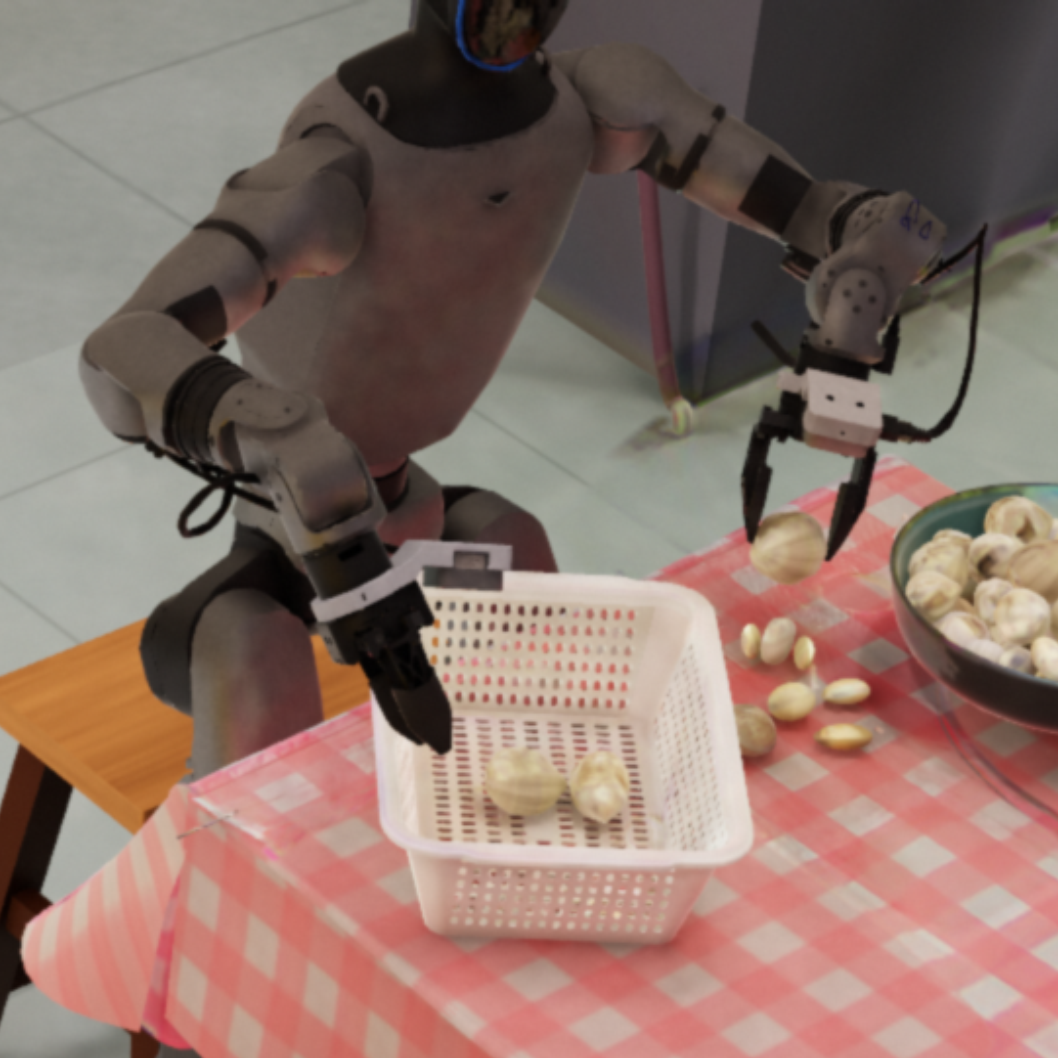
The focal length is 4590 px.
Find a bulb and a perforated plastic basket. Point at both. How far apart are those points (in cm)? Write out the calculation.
Bulb: pixel (773, 550), depth ≈ 301.4 cm
Perforated plastic basket: pixel (439, 882), depth ≈ 284.8 cm
Difference across the image ≈ 30.0 cm
Depth difference = 301.4 − 284.8 = 16.6 cm
Total distance = √(difference across the image² + depth difference²) = √(30.0² + 16.6²) = 34.3 cm
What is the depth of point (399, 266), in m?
3.060
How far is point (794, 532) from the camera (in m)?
3.017
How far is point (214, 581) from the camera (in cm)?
327.3
